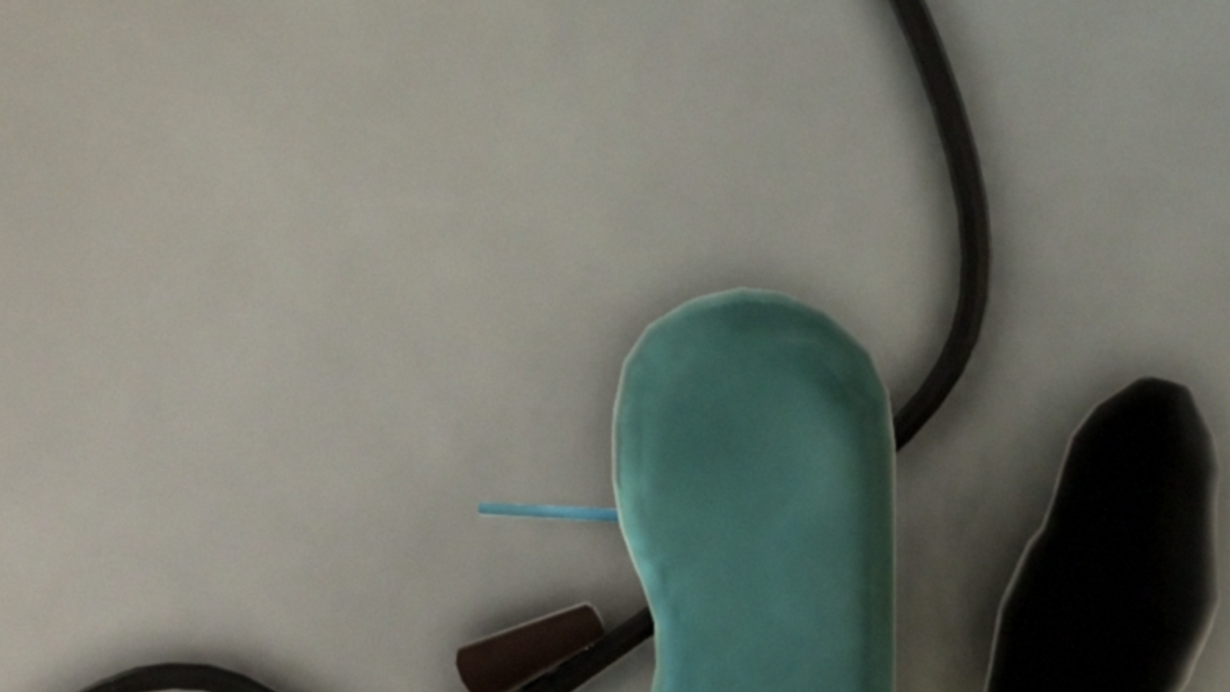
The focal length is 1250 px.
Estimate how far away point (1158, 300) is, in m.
0.141
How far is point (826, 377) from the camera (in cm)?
10.6
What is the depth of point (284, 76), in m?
0.137
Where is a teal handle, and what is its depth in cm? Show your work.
Position in the image: (747, 422)
Endpoints: (651, 687), (895, 687)
Span in the image = 895 - 651 = 244 px
Actual span: about 2.2 cm
Depth = focal length * actual span / span in the image = 1250 * 2.2 / 244 = 11.3 cm
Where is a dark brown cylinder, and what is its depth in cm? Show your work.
Position in the image: (553, 636)
Endpoints: (461, 682), (599, 613)
Span in the image = sqrt((599 - 461)^2 + (682 - 613)^2) = 154 px
Actual span: about 1.7 cm
Depth = focal length * actual span / span in the image = 1250 * 1.7 / 154 = 13.8 cm
